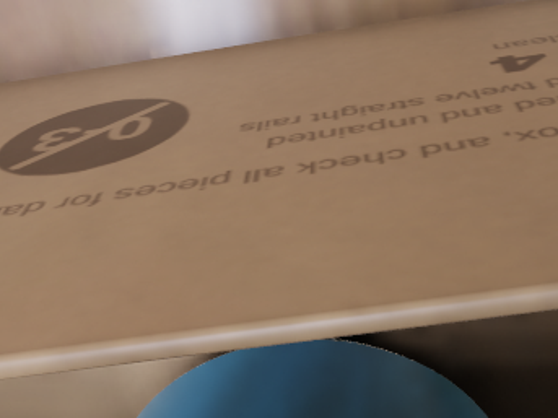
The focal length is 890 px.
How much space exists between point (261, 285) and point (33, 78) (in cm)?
6.8

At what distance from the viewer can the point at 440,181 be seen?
0.068 meters

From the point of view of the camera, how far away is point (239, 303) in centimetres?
5.7

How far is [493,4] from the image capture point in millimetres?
110

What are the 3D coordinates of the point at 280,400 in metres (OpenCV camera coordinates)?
(0.000, 0.023, 0.106)

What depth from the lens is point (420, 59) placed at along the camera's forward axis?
0.313ft

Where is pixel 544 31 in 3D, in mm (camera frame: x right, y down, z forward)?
(29, -19, 96)

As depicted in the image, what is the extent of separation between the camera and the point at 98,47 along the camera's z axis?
116mm

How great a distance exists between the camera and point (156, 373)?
0.134 meters

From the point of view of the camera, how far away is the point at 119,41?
0.378 feet

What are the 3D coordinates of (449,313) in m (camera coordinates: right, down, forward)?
(0.010, 0.006, 0.053)

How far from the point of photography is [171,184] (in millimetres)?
77

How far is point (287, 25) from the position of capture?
0.113 m
